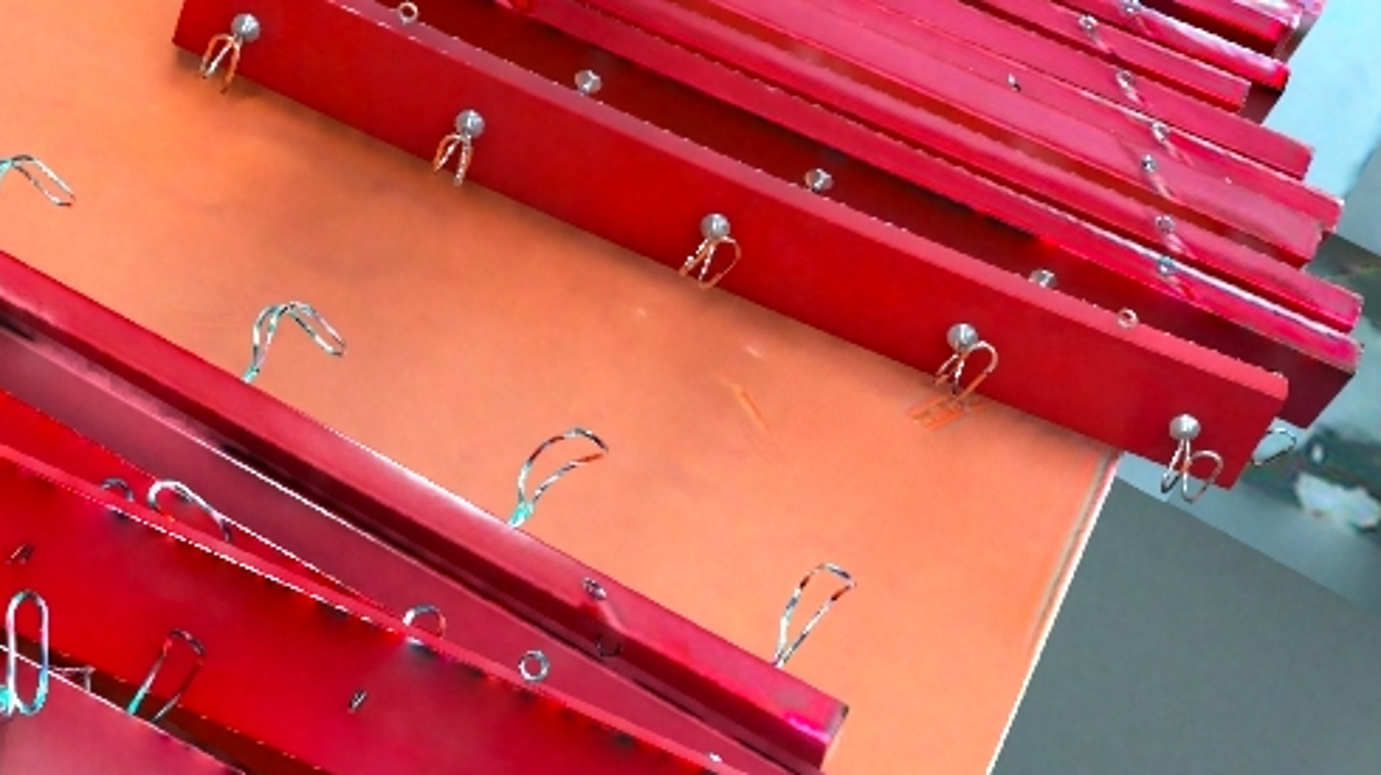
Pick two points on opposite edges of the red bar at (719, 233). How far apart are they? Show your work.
Physical size ≈ 4.6 cm
Endpoints: (699, 284), (748, 166)
Size in pixels = sqrt((748 - 699)^2 + (284 - 166)^2) = 128 px
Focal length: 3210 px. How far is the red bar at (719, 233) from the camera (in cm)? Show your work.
Distance = focal length * physical size / size in pixels = 3210 * 4.6 / 128 = 115.4 cm
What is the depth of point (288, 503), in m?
0.90
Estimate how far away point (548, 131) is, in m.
1.11
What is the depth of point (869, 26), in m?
1.19
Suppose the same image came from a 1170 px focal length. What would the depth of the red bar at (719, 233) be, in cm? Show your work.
Distance = focal length * physical size / size in pixels = 1170 * 4.6 / 128 = 42.0 cm
